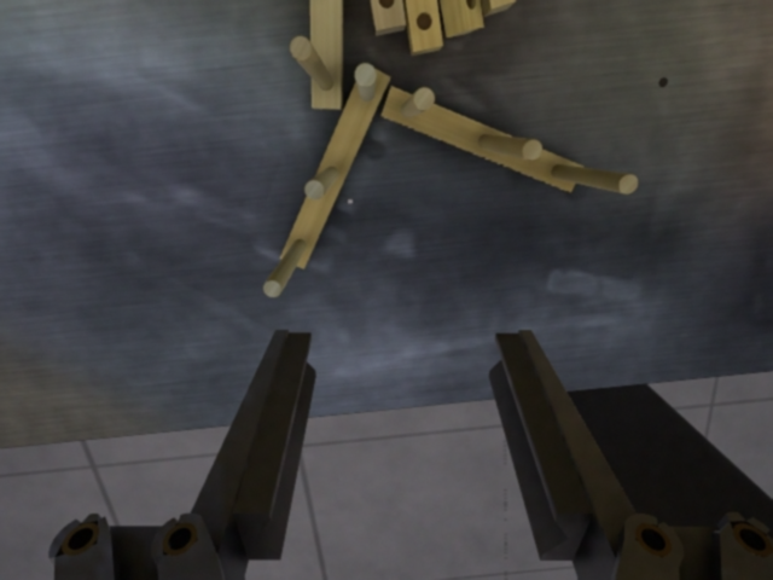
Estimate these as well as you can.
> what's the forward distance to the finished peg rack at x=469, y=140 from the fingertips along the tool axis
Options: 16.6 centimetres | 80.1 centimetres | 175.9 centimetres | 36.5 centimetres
16.6 centimetres
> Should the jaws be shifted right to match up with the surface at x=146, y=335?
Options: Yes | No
No
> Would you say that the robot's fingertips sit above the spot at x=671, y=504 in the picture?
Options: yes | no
yes
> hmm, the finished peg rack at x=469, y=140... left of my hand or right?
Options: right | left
right
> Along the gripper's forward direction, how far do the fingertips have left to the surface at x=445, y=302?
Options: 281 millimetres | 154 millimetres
154 millimetres
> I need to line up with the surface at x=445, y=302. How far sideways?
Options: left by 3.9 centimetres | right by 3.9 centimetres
right by 3.9 centimetres
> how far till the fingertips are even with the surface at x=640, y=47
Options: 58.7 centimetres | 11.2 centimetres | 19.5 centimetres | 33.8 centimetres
19.5 centimetres
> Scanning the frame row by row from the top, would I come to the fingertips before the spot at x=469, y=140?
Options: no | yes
no
